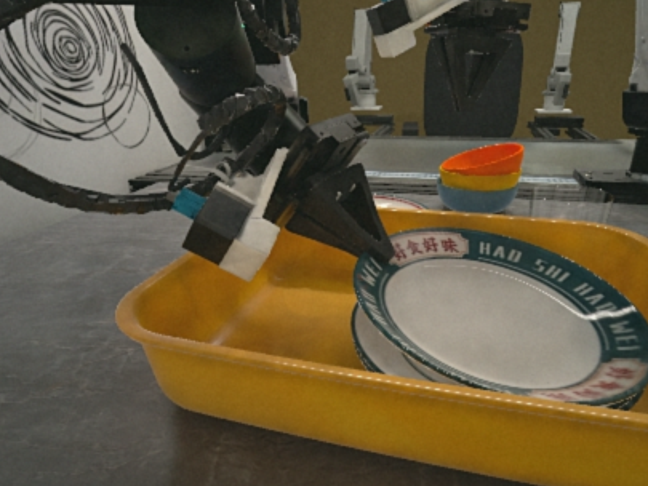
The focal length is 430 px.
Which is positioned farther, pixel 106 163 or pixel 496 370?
pixel 106 163

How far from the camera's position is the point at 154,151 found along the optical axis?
945mm

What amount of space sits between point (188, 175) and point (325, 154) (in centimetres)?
62.1

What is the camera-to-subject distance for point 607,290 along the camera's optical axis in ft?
0.983

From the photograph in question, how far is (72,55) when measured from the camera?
0.748m

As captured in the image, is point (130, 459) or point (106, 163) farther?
point (106, 163)

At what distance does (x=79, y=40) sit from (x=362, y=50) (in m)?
0.836

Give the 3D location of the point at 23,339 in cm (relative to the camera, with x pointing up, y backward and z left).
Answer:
(-8.1, -37.8, 24.6)

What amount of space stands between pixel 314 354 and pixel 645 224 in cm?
49.7

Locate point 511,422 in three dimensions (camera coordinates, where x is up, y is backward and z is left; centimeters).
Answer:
(-8.2, -18.5, -8.6)

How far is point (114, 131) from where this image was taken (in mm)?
838

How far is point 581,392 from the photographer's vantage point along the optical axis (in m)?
0.216

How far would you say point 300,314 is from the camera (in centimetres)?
38.1

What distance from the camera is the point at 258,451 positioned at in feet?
0.819

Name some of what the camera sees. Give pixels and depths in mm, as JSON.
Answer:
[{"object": "plate", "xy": [488, 312], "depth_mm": 294}, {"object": "yellowish bowl", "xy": [484, 184], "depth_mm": 550}]

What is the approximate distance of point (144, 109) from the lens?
35.80 inches

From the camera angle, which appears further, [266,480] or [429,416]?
[266,480]

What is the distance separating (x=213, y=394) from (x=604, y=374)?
22.6 centimetres
